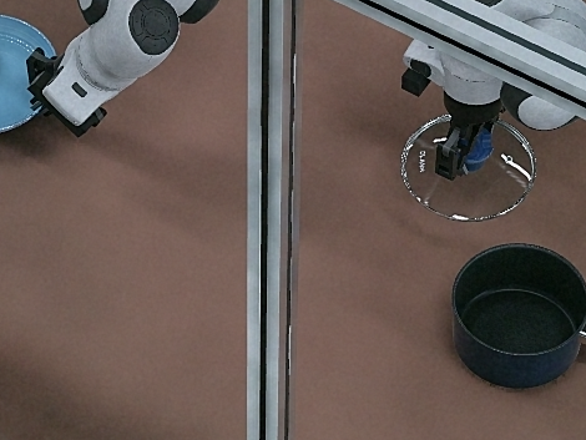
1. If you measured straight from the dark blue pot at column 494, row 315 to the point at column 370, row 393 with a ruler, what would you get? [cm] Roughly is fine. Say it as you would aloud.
Twenty centimetres
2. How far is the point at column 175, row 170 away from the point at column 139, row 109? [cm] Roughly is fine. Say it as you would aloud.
Eleven centimetres
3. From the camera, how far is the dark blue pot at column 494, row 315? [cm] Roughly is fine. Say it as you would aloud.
Four hundred thirty-five centimetres
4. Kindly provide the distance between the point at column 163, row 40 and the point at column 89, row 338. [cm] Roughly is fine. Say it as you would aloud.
Forty centimetres
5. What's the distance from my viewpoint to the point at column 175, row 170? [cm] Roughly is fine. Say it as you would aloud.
Four hundred forty-nine centimetres
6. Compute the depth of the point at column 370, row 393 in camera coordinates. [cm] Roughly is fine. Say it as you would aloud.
Four hundred twenty-eight centimetres
